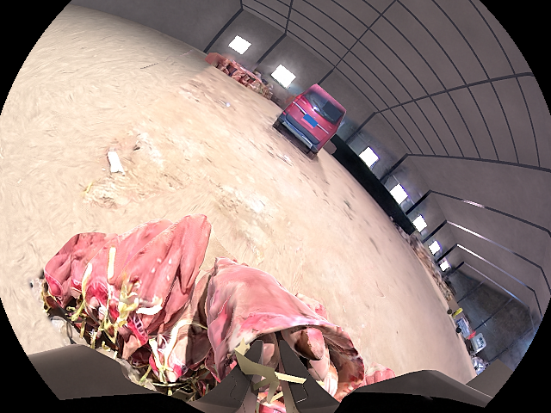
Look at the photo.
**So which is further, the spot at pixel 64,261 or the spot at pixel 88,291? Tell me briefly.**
The spot at pixel 64,261 is further.

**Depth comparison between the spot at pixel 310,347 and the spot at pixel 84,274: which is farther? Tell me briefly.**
The spot at pixel 84,274, it's more distant.

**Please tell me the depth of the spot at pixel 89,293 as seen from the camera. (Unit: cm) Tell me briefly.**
I'd estimate 25.6 centimeters.

